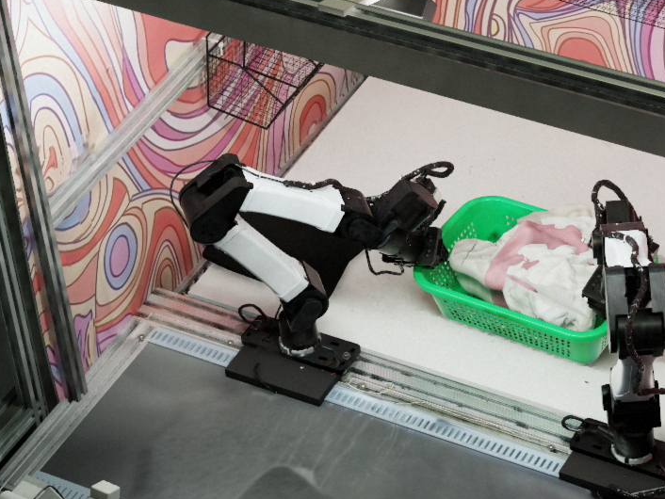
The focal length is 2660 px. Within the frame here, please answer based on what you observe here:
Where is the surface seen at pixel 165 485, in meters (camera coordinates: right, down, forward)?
(-0.268, 0.379, 4.264)

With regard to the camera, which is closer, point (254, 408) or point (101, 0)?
point (101, 0)

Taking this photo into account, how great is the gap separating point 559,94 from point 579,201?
1273 millimetres

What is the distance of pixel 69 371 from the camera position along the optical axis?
438.2 cm

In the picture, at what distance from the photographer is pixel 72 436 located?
436.7 cm

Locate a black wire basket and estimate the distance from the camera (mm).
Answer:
(316, 72), 4543 mm

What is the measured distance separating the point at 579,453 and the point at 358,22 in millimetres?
986

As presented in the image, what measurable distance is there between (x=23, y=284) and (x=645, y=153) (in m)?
1.197

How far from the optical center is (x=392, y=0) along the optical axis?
3.632 meters

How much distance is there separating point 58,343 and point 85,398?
0.125 m

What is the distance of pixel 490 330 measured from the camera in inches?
174.97

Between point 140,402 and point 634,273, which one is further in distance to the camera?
point 140,402

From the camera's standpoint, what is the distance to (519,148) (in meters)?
4.824

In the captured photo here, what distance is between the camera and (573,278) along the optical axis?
4.354m

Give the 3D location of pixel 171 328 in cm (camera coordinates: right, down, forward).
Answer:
(-27.5, 13.5, 454.4)

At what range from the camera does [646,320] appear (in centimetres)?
387.5

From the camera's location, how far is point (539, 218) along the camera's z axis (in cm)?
450.2
